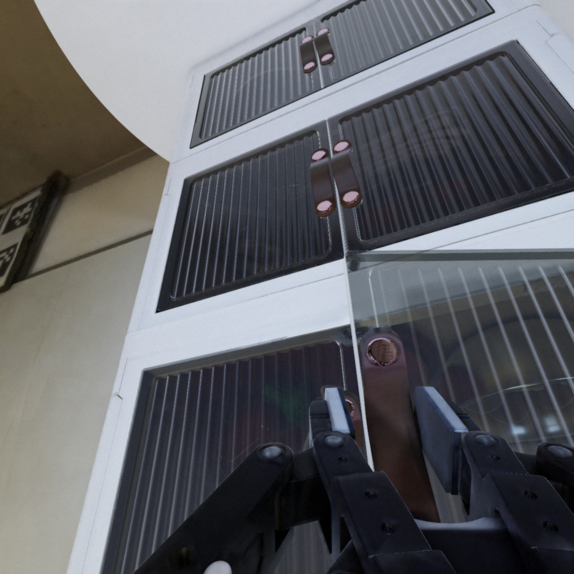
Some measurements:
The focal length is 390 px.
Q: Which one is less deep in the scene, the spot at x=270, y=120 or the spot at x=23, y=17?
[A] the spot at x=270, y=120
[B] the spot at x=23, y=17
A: [A] the spot at x=270, y=120
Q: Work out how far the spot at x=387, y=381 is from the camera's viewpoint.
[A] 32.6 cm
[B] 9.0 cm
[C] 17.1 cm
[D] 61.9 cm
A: [C] 17.1 cm
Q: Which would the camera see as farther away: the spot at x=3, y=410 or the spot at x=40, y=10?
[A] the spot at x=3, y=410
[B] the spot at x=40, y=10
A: [A] the spot at x=3, y=410
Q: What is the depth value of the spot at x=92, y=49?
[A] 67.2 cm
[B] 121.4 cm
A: [A] 67.2 cm
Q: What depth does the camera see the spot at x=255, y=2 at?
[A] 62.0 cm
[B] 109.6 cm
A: [A] 62.0 cm
